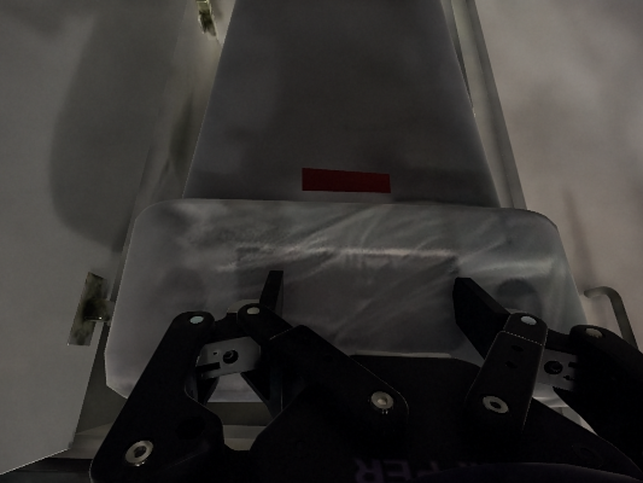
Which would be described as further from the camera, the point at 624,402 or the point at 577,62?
the point at 577,62

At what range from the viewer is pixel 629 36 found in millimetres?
454

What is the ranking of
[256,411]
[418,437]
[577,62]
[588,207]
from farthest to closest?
[256,411]
[577,62]
[588,207]
[418,437]

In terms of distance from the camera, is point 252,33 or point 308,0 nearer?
point 252,33

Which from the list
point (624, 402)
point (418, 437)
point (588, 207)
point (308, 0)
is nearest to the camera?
point (418, 437)

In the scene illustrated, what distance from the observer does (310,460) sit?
2.47 inches

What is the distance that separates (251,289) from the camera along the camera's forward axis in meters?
0.16

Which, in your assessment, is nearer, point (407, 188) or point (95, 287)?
point (407, 188)

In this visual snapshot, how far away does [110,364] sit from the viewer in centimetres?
15.6

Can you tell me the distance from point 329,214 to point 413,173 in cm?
7.7

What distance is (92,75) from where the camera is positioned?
259mm

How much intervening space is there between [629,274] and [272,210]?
0.37 metres

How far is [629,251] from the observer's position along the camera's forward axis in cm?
33.3

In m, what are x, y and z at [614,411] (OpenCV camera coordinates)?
(0.087, 0.050, 0.096)

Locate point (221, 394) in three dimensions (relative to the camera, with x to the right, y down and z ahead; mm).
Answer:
(-48, 72, 147)

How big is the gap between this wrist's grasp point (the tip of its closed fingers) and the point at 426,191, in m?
0.08

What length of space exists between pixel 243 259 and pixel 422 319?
0.10m

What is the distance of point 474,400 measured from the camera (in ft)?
0.24

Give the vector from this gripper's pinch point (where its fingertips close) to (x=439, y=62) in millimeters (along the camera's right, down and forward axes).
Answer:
(75, -170, 90)

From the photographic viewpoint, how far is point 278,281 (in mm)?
140

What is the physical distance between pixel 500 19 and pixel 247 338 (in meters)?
0.57

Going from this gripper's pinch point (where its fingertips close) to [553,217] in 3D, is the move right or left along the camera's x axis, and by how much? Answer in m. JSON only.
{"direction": "right", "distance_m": 0.226}

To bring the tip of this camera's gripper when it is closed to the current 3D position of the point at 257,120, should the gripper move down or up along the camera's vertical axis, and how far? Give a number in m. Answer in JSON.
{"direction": "up", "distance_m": 0.111}

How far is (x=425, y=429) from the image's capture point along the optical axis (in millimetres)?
71

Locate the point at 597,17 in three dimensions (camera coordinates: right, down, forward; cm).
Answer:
(40.2, -32.7, 46.8)

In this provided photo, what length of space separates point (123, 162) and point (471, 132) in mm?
321
